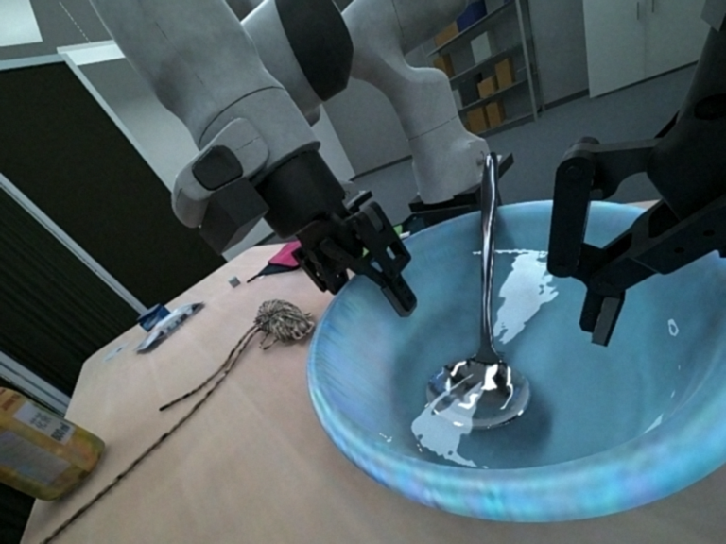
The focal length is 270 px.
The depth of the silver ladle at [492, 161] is 28.8 centimeters.
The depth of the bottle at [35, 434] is 33.9 centimeters.
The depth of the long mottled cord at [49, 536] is 30.2 centimeters.
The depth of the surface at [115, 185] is 134.2 centimeters.
